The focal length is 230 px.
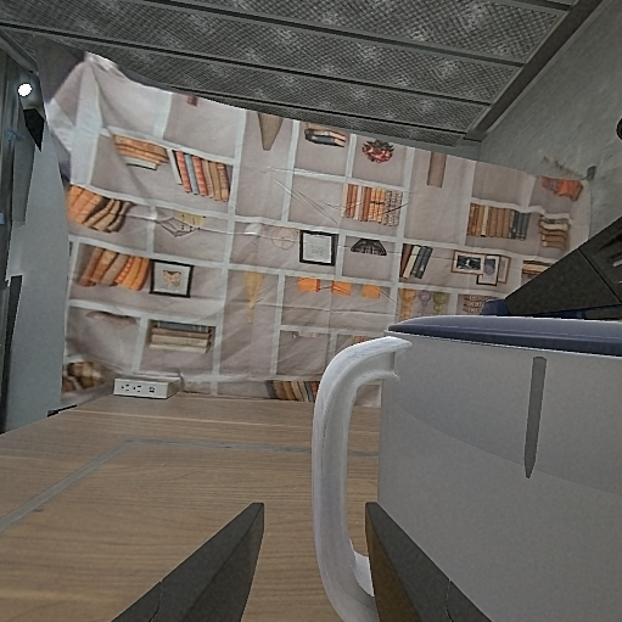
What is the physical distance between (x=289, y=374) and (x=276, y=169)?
60.8 centimetres

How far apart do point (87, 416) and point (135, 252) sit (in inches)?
16.71

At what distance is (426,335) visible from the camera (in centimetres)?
10.0

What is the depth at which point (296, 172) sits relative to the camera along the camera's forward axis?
28.34 inches

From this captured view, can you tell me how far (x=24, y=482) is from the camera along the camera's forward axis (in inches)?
13.38

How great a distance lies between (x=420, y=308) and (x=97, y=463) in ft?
2.67

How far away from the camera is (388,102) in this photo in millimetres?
1374

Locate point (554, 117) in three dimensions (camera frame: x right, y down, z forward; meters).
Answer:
(1.102, -0.857, 0.993)

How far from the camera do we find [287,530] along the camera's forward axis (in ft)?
0.90

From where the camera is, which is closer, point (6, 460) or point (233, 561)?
point (233, 561)

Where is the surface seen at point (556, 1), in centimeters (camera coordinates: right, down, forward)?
(94.2, -116.1, 86.7)

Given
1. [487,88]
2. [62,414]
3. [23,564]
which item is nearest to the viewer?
[23,564]

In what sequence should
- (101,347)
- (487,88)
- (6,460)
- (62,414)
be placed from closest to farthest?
(6,460) < (62,414) < (101,347) < (487,88)

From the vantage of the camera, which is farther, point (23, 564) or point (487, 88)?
point (487, 88)

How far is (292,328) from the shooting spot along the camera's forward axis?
69.6 cm

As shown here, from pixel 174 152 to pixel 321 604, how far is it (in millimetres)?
933

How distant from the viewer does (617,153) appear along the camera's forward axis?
0.73 metres

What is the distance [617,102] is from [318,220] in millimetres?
1134

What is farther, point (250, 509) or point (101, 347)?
point (101, 347)

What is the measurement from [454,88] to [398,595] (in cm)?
186.4

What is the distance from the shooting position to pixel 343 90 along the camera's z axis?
1.36m

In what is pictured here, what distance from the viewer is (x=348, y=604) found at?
10.9 cm

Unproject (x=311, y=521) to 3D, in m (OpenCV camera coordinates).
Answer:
(0.003, 0.278, 0.286)
